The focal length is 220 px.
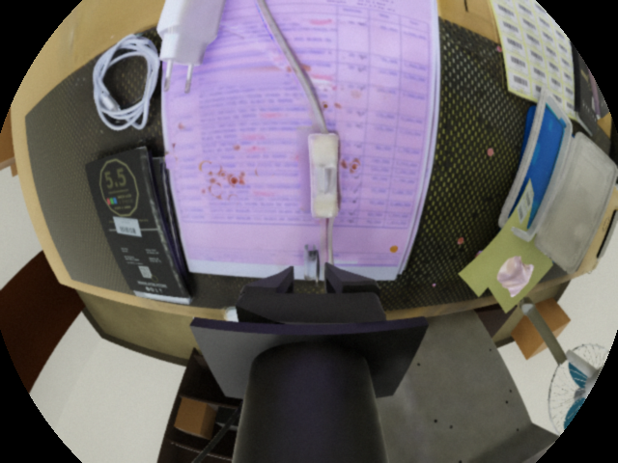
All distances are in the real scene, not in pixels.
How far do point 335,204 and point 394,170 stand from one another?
54mm

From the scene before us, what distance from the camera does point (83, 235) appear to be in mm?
194

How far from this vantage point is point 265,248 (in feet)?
0.637

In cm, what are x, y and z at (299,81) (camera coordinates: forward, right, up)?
(12.8, -0.6, 10.2)

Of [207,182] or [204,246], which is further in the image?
[204,246]

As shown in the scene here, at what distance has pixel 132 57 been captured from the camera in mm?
108

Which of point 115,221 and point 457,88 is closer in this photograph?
point 457,88

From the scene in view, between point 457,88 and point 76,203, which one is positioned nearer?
point 457,88

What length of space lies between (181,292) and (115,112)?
0.190 metres

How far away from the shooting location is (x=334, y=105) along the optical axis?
13.8 cm

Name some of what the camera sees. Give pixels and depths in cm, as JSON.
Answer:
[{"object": "white charger plug", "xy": [181, 29], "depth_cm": 8.0}, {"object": "coiled white cable", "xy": [108, 106], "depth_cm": 11.4}, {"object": "yellow-green paper sheet", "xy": [486, 272], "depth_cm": 19.5}, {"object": "black box", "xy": [109, 179], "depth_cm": 14.3}, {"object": "plastic clamshell case", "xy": [557, 241], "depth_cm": 15.7}]

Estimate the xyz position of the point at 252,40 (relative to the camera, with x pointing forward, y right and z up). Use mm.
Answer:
(113, -40, 135)

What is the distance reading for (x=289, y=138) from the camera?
150 mm

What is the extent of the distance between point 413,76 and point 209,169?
0.172m

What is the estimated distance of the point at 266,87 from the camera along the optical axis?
0.431 ft

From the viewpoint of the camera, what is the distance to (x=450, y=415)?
0.145 meters

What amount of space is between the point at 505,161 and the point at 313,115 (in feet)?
0.630

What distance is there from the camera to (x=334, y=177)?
0.148 meters
